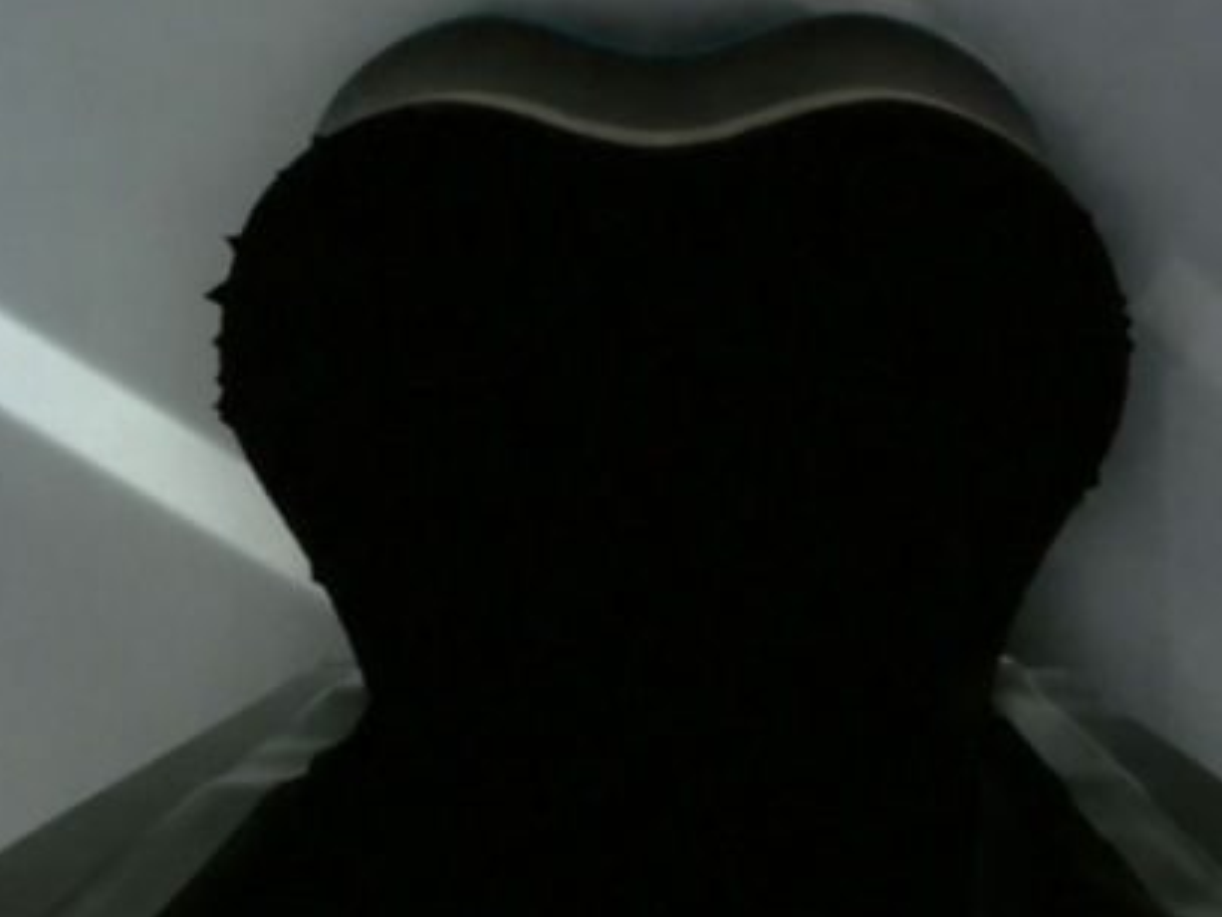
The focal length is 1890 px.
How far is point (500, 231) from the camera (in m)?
0.08
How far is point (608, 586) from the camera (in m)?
0.08
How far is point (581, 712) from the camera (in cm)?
8.6
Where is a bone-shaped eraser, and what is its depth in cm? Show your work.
Pixel: (760, 494)
Opposite edges: (251, 468), (1099, 468)
Span in the image = 1099 - 251 = 848 px
True span: about 3.7 cm
Depth = focal length * true span / span in the image = 1890 * 3.7 / 848 = 8.2 cm
